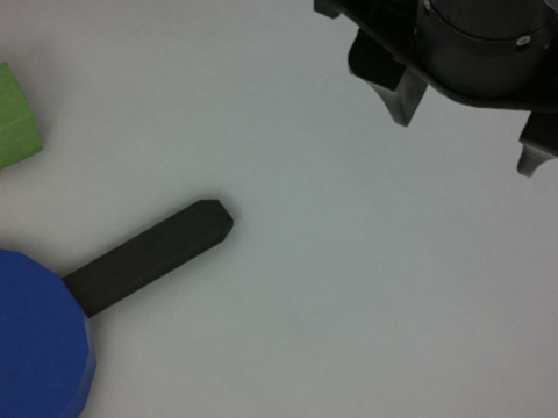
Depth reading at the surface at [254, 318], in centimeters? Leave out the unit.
112.6
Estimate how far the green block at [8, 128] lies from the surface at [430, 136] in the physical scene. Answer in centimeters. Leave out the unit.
20.1
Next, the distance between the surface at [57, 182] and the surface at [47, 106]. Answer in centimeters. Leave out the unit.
4.4
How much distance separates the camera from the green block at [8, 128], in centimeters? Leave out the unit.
114.4
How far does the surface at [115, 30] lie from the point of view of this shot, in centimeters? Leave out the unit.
120.6
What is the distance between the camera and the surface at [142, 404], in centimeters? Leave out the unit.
110.8
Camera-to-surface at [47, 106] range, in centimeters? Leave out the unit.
118.8
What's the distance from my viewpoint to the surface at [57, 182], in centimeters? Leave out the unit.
116.7
